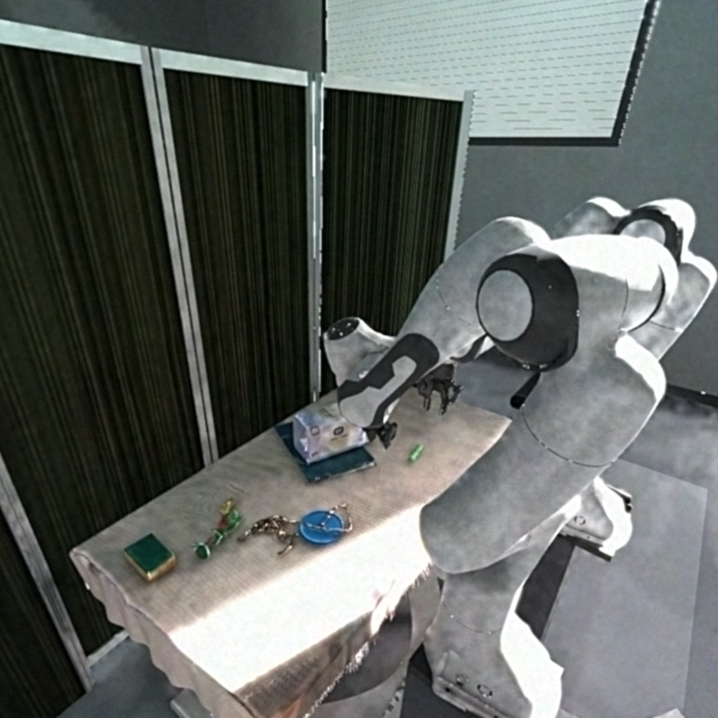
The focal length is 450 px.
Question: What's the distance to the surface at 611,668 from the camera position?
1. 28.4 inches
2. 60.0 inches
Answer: 2

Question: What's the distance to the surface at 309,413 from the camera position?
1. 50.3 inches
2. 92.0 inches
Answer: 1

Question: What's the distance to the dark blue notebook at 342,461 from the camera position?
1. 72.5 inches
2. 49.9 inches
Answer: 2

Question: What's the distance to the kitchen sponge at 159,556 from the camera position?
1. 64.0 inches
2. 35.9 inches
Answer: 2

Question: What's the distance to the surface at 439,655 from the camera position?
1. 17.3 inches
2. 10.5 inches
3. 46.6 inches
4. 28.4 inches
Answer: 4

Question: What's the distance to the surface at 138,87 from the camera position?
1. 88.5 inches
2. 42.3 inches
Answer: 2

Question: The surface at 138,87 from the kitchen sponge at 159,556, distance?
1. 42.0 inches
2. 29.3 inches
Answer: 1

